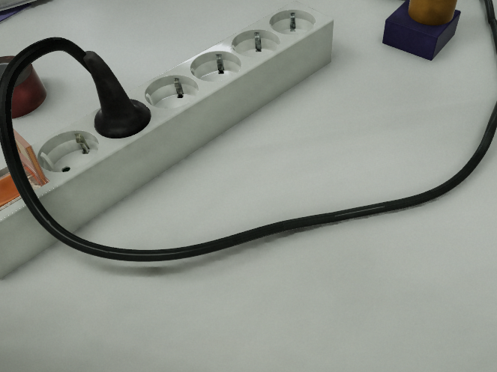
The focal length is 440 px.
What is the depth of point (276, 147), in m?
0.343
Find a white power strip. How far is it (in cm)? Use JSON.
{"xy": [238, 67], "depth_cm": 35.0}
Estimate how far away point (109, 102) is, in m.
0.284
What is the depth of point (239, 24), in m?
0.442
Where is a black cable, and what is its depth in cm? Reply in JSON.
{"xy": [285, 225], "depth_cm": 28.5}
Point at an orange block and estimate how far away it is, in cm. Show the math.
Position in the image: (439, 9)
Opposite edges: (409, 3), (454, 9)
Apparent size = sqrt((454 - 409)^2 + (9 - 3)^2) = 45 px
True size ≈ 4.0 cm
Distance from the camera = focal length * true size / apparent size = 440 * 4.0 / 45 = 39.1 cm
